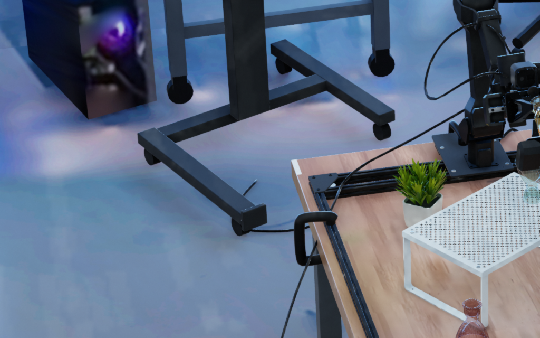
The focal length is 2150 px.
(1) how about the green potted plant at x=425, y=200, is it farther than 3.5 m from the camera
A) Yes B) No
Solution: A) Yes
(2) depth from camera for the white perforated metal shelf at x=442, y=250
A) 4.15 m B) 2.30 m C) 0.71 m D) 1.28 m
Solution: A) 4.15 m
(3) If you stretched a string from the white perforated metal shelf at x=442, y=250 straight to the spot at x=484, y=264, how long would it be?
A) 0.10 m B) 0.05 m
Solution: A) 0.10 m
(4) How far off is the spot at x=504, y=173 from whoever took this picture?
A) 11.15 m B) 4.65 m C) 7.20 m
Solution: B) 4.65 m
